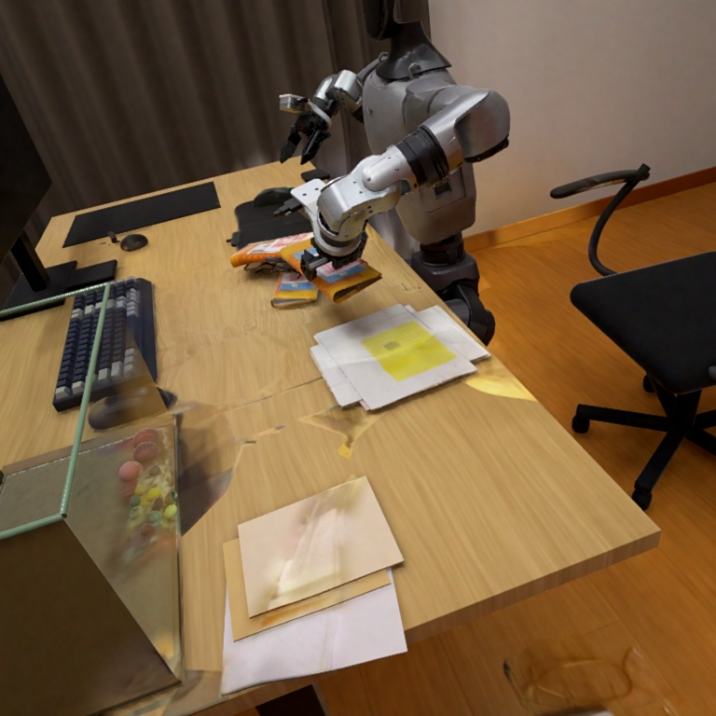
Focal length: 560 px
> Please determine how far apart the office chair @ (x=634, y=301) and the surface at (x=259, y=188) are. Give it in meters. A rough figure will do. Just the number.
1.0
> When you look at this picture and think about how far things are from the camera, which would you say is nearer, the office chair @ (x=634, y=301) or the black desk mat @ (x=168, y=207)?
office chair
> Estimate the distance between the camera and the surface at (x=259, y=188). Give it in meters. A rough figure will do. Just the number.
1.6
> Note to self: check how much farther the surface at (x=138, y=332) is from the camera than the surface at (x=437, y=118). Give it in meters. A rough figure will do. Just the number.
0.3
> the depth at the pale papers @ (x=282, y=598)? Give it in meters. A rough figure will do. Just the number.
0.5
